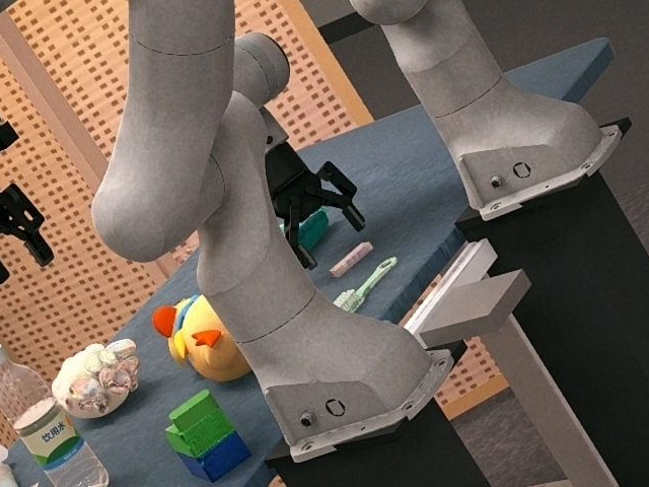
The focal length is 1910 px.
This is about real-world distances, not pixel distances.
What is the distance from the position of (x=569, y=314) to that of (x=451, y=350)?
424 millimetres

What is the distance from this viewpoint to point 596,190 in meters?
2.53

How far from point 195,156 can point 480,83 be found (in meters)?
0.56

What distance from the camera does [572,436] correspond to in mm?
3161

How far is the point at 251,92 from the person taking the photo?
8.243ft

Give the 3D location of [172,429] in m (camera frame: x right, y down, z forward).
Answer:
(-0.177, 0.217, 2.229)

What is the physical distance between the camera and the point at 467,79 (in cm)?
243.1

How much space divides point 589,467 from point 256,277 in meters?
1.26

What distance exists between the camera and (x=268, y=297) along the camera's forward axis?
6.839ft

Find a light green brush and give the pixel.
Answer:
[352,299]

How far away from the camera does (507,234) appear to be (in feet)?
8.19

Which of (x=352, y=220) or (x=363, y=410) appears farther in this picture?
(x=352, y=220)

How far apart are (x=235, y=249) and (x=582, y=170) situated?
1.752ft

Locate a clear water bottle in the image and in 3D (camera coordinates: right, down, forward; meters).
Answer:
[24, 395], at (-0.368, 0.186, 2.343)

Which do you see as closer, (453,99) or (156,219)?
(156,219)

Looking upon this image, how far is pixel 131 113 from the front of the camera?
1997 mm

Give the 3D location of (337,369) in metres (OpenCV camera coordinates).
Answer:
(0.014, 0.137, 2.076)

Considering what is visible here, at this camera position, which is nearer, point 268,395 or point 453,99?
point 268,395

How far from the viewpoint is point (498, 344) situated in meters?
3.13
